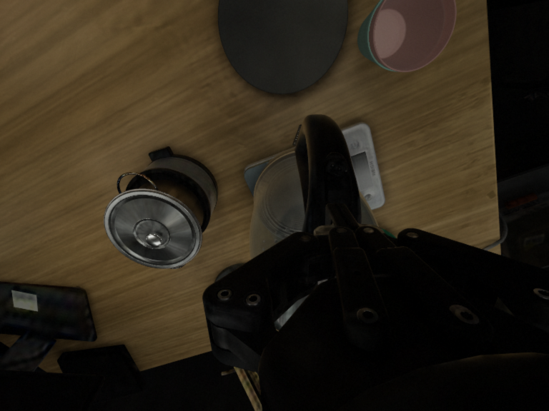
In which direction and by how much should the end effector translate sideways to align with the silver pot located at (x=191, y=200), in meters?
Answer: Left by 0.152 m.
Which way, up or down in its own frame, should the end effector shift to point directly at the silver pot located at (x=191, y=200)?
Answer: Down.
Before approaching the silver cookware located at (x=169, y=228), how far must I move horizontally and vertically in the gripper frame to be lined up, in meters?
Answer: Left by 0.172 m / down by 0.078 m.
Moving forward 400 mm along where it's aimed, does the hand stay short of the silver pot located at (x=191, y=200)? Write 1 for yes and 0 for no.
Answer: 0
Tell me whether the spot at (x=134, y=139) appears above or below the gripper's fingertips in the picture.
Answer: Above.
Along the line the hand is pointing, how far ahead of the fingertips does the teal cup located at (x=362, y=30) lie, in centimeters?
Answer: About 19.9 cm.
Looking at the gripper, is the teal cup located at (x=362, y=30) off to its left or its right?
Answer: Right.
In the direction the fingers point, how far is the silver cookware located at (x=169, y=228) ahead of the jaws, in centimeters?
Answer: About 13.7 cm.
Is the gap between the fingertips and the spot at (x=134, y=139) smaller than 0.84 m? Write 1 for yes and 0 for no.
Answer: 1
